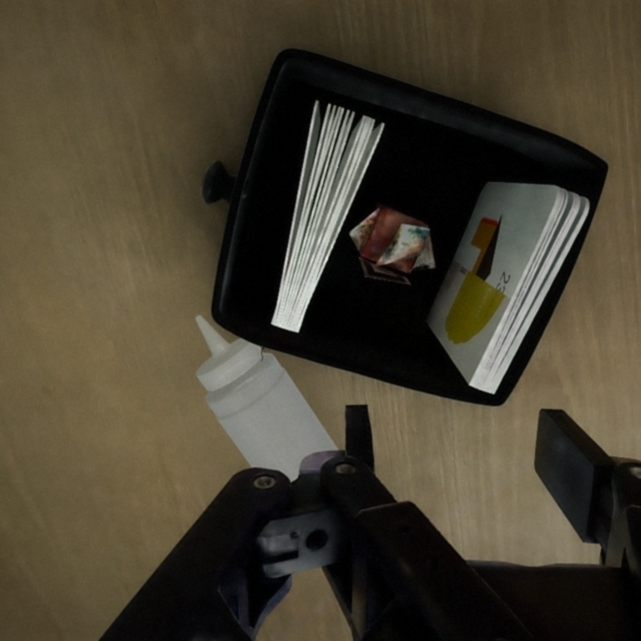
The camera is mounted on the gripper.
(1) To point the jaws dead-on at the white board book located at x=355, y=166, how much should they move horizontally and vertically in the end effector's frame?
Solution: 30 mm left, then 84 mm up.
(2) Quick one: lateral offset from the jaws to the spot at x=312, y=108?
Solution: 53 mm left.
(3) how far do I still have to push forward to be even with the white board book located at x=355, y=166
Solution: 51 mm.
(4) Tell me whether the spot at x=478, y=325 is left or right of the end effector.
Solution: Right.
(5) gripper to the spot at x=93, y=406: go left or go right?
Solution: Left.
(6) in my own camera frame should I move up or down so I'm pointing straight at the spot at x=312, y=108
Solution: Up.
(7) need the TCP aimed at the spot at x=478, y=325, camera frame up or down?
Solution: Up.
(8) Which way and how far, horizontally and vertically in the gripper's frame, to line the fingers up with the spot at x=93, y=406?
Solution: 203 mm left, then 66 mm down.
